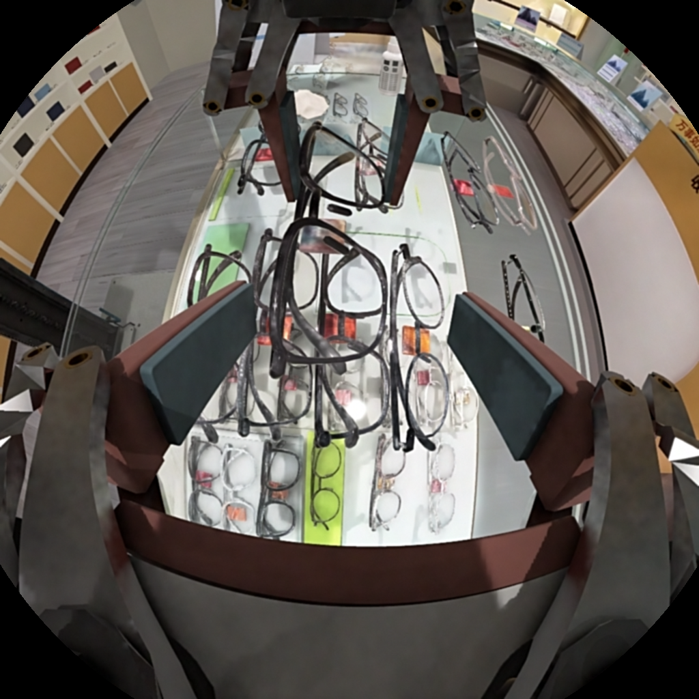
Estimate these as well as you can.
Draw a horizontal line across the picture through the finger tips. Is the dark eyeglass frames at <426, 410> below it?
yes
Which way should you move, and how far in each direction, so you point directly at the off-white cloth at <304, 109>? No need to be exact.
left: 6 cm, up: 19 cm
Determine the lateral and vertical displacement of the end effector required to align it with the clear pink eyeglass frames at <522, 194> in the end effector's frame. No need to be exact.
right: 17 cm, up: 7 cm
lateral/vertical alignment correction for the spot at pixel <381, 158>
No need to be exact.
right: 3 cm, up: 10 cm
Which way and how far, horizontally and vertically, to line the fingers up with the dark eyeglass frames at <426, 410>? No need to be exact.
right: 5 cm, down: 8 cm
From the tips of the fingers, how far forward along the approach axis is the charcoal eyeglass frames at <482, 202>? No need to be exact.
approx. 16 cm
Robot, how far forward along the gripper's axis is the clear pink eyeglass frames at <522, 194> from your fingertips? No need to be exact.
approx. 17 cm
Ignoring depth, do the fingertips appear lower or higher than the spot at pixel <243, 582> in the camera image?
higher
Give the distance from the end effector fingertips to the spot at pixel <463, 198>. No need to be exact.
approx. 22 cm
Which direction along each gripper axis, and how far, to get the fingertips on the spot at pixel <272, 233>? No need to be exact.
left: 6 cm, up: 2 cm, forward: 11 cm
